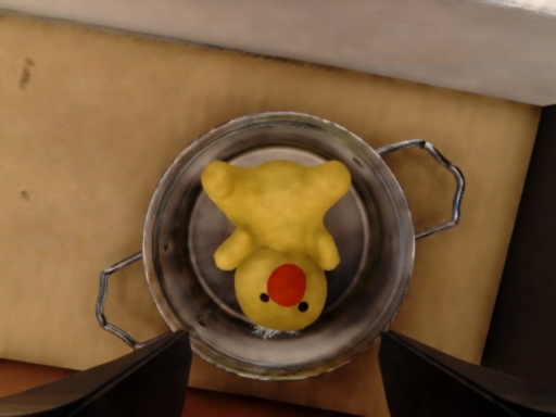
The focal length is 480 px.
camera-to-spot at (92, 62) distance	19.8 cm
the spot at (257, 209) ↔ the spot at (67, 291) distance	9.4 cm
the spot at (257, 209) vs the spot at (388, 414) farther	the spot at (388, 414)
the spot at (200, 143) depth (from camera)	17.0 cm
